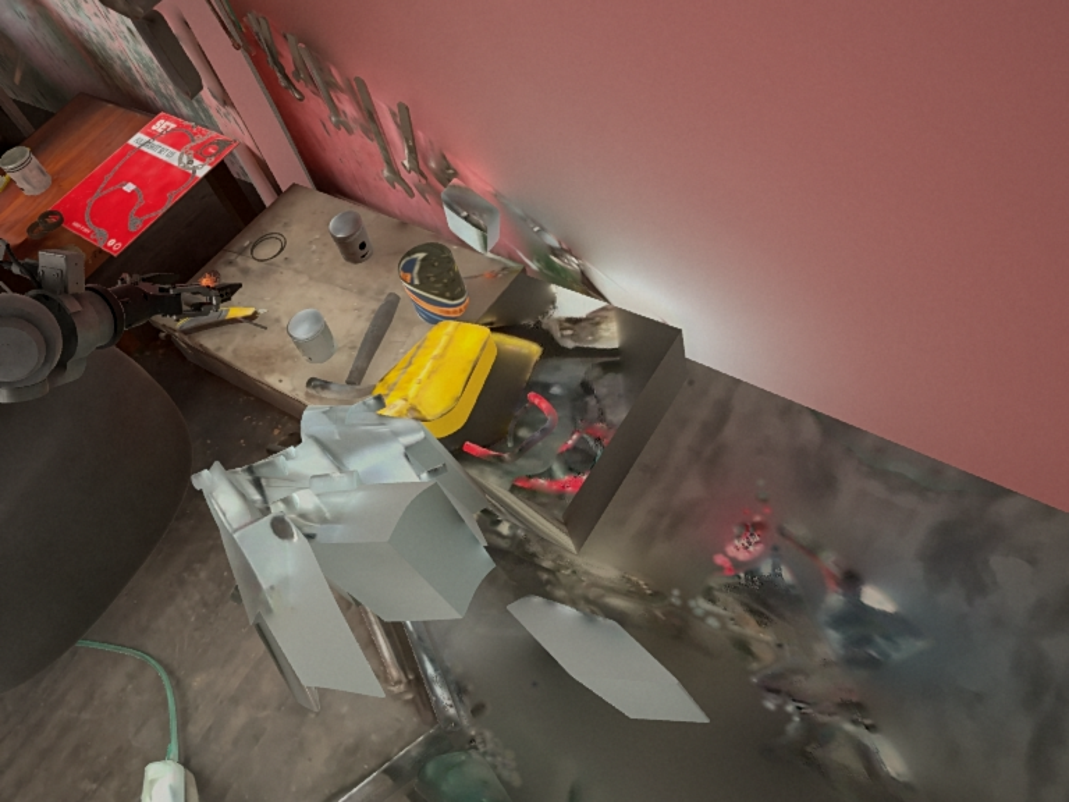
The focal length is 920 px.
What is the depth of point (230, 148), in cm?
163.9
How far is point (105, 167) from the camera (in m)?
1.69
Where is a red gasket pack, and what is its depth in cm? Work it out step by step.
Location: (170, 162)
Endpoints: (79, 235), (200, 126)
Apparent size = √((200 − 79)² + (235 − 126)²) = 163 px
Real size ≈ 29.9 cm
Depth = focal length × real size / apparent size = 920 × 29.9 / 163 = 168.8 cm
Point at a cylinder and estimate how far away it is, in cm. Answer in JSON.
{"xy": [17, 166], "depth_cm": 163.8}
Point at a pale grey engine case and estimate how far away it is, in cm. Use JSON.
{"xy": [412, 557], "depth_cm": 93.9}
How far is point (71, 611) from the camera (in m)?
1.25
